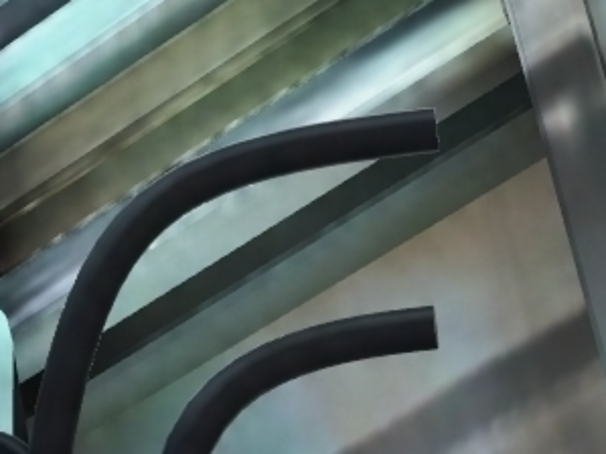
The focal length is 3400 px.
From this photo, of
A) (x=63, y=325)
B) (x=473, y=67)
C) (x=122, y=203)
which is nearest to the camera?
(x=63, y=325)

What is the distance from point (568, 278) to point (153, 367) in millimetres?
81

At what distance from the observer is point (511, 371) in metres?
0.54

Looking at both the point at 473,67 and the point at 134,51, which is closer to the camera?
the point at 473,67

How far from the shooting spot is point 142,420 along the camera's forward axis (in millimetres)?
585

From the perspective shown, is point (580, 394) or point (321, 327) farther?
point (580, 394)

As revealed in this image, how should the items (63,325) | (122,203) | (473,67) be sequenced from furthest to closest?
(122,203), (473,67), (63,325)

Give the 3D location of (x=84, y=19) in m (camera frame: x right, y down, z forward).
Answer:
(-0.037, -0.035, 0.572)

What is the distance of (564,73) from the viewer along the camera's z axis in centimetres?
49.8

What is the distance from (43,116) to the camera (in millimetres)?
581

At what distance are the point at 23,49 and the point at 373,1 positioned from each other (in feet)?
0.23

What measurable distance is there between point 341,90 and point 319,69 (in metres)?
0.02

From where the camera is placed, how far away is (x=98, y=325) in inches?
18.85

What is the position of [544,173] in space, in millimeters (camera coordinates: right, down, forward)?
(39, -9, 544)

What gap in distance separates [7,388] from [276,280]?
0.05m

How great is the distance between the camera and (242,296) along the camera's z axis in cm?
56.2

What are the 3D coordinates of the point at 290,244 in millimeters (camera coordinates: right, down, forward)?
(-2, 3, 562)

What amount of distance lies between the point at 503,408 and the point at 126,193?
0.08 meters

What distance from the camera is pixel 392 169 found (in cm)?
55.0

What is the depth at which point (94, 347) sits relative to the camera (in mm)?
478

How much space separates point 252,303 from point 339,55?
0.152 feet

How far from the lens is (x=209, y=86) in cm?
54.9

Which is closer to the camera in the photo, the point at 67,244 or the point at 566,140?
the point at 566,140
